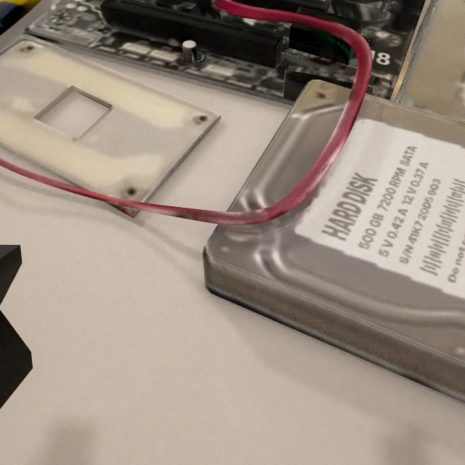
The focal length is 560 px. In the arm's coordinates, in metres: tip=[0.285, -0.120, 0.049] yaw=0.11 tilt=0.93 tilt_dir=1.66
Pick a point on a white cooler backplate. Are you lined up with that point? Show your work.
White cooler backplate: at (11, 83)
Where the gripper would land if lowered vertically: (254, 420)
Error right in the picture ≈ -0.111 m
Error up in the picture ≈ 0.145 m
Picture right, in the arm's axes = (cos(yaw), sin(yaw)) = (cos(0.11), sin(0.11)) = (0.994, 0.110)
Picture up, in the arm's axes = (-sin(yaw), cos(yaw)) = (-0.110, 0.994)
Move = error right × picture right + error up × picture up = -0.111 × (0.994, 0.110) + 0.145 × (-0.110, 0.994) = (-0.126, 0.132) m
Goal = tip + move = (0.285, -0.120) + (-0.126, 0.132) = (0.159, 0.012) m
Length of the move = √((-0.126)² + 0.132²) = 0.182 m
Lined up (within 0.02 m)? 0.182 ≥ 0.02, so no
